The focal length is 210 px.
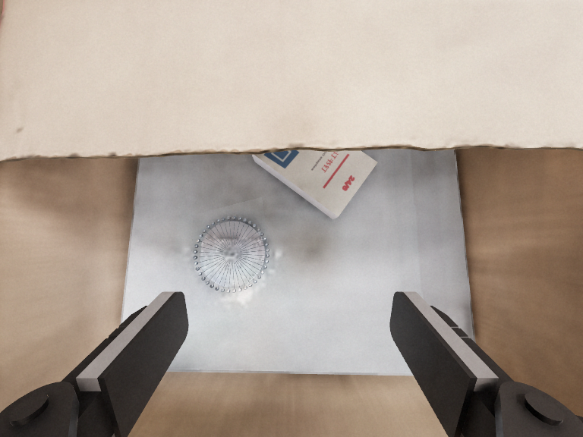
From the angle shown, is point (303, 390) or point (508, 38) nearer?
point (508, 38)

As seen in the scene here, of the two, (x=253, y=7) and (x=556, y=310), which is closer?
(x=253, y=7)

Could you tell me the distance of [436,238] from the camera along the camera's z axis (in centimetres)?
20.7

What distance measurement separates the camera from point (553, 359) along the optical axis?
0.434 ft

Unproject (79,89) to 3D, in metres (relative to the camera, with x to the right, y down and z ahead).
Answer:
(-0.104, -0.063, 0.104)

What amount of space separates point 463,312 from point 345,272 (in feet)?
0.349

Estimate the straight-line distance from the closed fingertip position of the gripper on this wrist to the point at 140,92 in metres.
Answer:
0.121

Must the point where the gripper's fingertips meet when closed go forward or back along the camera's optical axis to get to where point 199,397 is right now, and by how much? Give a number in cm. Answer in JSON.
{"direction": "forward", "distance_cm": 7.4}

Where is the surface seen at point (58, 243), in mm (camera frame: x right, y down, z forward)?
(-158, 17, 145)

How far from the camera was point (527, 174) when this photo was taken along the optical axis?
14.7 centimetres

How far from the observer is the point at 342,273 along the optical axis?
226 millimetres

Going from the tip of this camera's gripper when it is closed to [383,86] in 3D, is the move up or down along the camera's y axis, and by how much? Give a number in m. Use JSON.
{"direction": "up", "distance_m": 0.096}

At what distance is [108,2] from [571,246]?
287 millimetres

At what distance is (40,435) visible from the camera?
0.038 meters

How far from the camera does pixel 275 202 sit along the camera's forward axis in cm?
23.4

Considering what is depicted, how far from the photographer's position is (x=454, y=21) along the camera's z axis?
10.3cm

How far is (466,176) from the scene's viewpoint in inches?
7.74

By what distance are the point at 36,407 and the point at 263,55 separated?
13.6 cm

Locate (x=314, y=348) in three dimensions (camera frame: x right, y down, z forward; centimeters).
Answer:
(2.1, 11.9, 19.4)

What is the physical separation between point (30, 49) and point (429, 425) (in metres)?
0.320

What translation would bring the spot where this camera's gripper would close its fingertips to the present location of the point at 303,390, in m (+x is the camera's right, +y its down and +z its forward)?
(0.011, 0.106, 0.082)

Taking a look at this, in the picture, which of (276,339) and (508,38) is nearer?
(508,38)

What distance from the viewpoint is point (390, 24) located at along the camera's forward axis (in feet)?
0.336

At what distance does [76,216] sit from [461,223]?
0.317 meters
